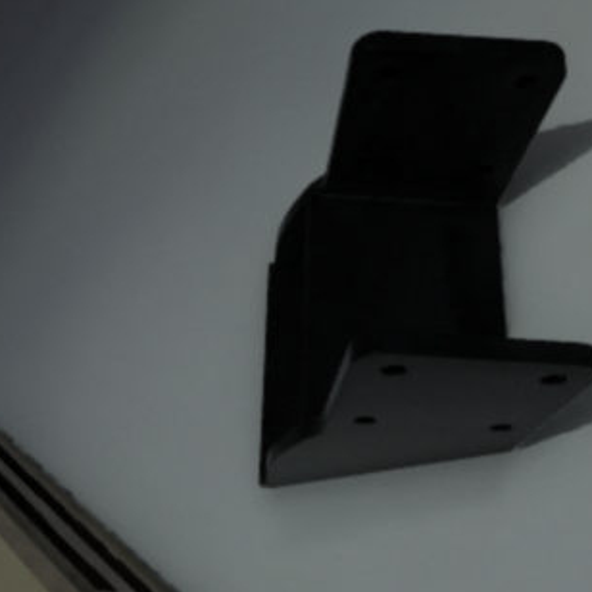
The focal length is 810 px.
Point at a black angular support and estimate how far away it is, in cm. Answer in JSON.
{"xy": [416, 348], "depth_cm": 17.5}
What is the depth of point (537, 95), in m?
0.220
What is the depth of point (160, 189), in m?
0.405
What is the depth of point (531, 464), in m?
0.236
